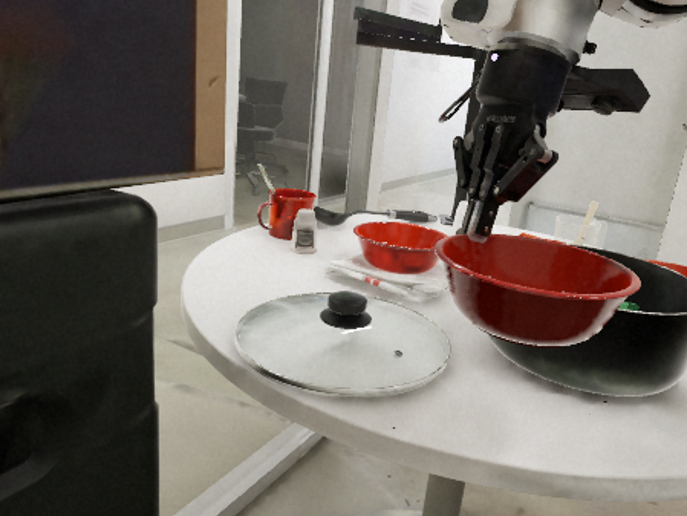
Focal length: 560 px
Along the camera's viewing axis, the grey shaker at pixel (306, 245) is 95.0 cm out.
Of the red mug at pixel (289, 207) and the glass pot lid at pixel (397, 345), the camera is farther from the red mug.
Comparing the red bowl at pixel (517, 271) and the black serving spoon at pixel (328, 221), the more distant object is the black serving spoon.
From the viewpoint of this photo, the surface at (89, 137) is 37.0 cm away.
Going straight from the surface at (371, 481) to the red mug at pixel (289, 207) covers 86.8 cm.
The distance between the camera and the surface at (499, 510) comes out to 143.1 cm.
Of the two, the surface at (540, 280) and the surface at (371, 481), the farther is the surface at (371, 481).
